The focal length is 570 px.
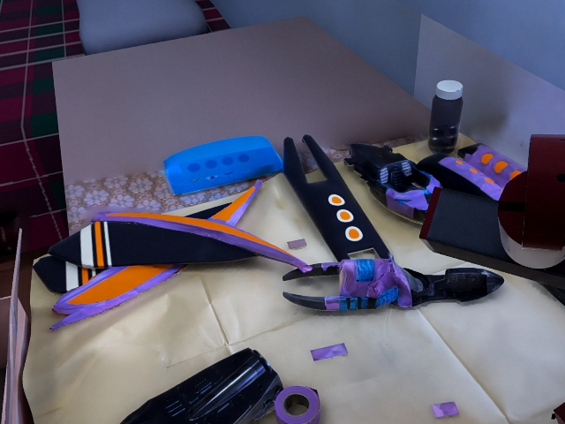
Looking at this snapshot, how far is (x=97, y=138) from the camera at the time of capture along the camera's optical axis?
1.036 meters

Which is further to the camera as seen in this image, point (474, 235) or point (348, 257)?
point (348, 257)

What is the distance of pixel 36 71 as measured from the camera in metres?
1.894

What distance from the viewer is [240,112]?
1.082 metres

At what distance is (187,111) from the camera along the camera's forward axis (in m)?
1.097

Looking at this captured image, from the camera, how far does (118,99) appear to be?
1156 millimetres

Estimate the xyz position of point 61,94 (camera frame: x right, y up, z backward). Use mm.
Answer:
(-459, 243, -1187)

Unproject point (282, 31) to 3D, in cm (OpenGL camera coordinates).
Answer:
(-0.1, 44.0, -139.9)

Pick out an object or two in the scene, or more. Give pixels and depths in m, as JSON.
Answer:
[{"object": "purple tape roll", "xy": [286, 394], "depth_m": 0.562}]

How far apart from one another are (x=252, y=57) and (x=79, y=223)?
617mm

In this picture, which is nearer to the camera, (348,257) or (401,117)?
(348,257)

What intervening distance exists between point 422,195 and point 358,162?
0.141m

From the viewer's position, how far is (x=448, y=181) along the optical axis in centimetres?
80.3

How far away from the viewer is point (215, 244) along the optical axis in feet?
2.439

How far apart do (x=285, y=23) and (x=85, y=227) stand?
838 millimetres

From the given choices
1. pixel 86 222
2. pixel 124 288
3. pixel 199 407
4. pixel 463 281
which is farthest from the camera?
pixel 86 222

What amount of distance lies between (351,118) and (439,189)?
24.12 inches

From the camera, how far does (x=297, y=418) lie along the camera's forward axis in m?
0.541
